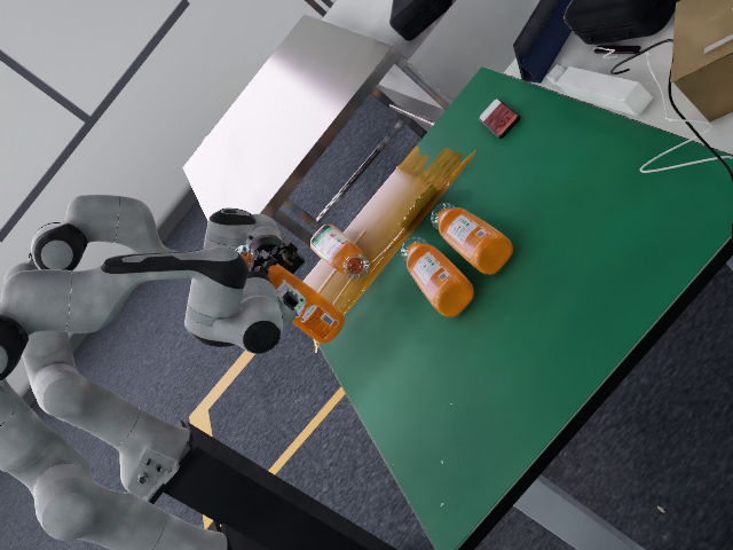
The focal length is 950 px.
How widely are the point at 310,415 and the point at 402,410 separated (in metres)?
1.814

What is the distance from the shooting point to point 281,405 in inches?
152.36

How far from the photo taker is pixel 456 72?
9.937 ft

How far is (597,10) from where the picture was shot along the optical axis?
2.017 m

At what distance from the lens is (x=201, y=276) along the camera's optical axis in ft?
5.617

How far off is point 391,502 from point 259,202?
1.014 m

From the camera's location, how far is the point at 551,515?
1.681m

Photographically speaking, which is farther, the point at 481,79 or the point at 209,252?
the point at 481,79

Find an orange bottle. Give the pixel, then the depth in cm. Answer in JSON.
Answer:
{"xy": [424, 262], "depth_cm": 200.4}

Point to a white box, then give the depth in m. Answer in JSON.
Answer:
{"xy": [590, 81], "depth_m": 1.956}

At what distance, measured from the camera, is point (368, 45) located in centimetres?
307.2

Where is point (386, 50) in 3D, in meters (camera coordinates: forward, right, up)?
(2.903, 0.061, 0.681)

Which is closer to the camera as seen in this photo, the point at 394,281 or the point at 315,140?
the point at 394,281

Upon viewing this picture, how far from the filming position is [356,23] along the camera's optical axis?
3.622m

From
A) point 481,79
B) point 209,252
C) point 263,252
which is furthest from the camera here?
point 481,79

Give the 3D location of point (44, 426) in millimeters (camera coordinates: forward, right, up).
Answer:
(1734, -586, -276)

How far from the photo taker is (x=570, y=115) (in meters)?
2.030

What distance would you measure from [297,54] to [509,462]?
2471mm

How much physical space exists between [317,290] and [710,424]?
1.006 metres
